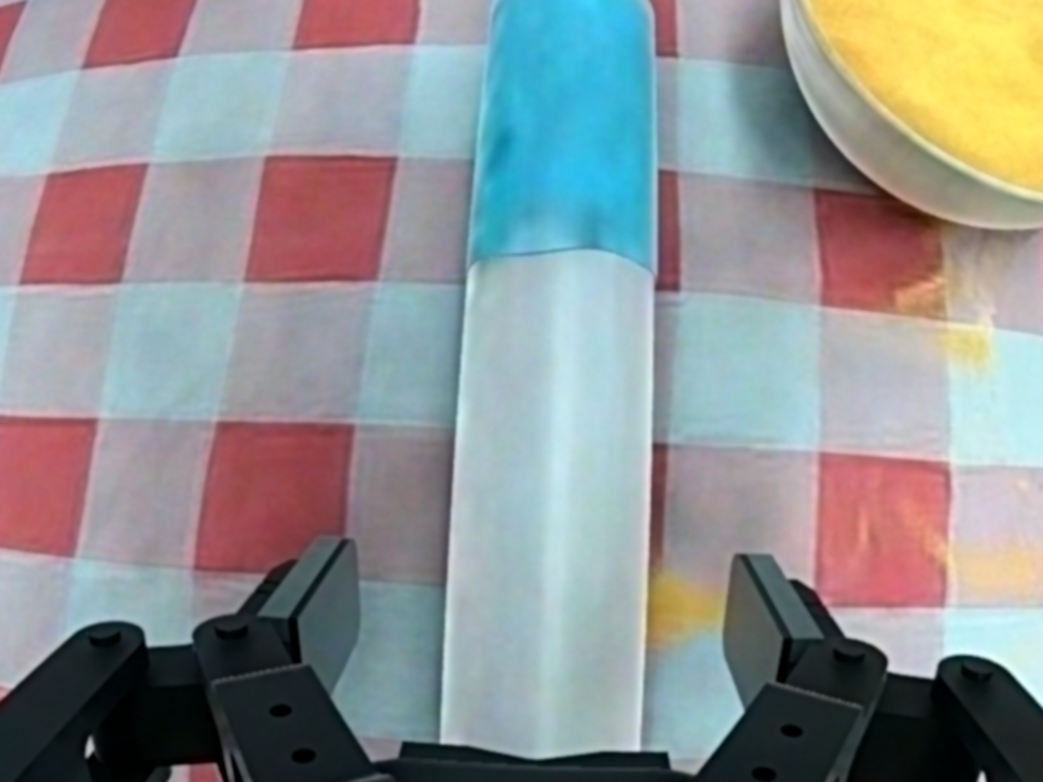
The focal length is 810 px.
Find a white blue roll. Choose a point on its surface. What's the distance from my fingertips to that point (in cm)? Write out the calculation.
Where the fingertips would meet: at (543, 590), depth ≈ 15.5 cm
White blue roll: at (544, 647), depth ≈ 15.4 cm
Forward = object depth - fingertip depth = 15.4 - 15.5 = -0.1 cm
Right of the fingertips ≈ 0.0 cm
Down from the fingertips ≈ 1.1 cm
Straight-line distance = √(forward² + right² + down²) = √((-0.1)² + 0.0² + 1.1²) = 1.1 cm
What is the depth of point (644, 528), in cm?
17.1
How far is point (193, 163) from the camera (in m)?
0.22
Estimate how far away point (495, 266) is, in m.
0.17
